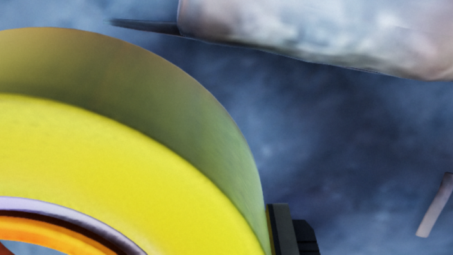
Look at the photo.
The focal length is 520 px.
> Sighting down the gripper, is the spot at <121, 35> within 0.03 meters of that line?
A) No
B) Yes
A
> What's the approach distance from the fingertips to the spot at <121, 35>?
A) 0.094 meters
B) 0.183 meters
A
> Please say if the spot at <47, 33> is on the left or right of the tool.
A) right
B) left
B
> Does reaching the spot at <401, 153> mean moving the hand left or right?
A) right
B) left
A
> If the hand keeps moving straight where it points, how far until the fingertips are level with the spot at <47, 33>? Report lengths in metres.
0.008 meters
> I need the approach-axis distance from the fingertips to the spot at <401, 153>.
A) 0.210 meters
B) 0.050 meters
C) 0.025 meters
D) 0.103 meters
D
> In the gripper's camera frame: up or down to point at the spot at <47, 33>?
A) up
B) down
A
